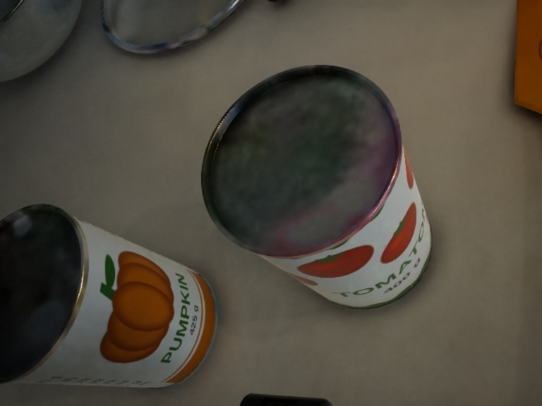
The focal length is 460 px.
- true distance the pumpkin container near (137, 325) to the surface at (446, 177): 0.177 metres
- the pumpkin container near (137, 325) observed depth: 0.212 metres
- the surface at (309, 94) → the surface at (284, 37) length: 0.182 metres
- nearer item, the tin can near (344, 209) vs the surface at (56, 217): The tin can near (344, 209)
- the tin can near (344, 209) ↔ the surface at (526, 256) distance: 0.123 metres
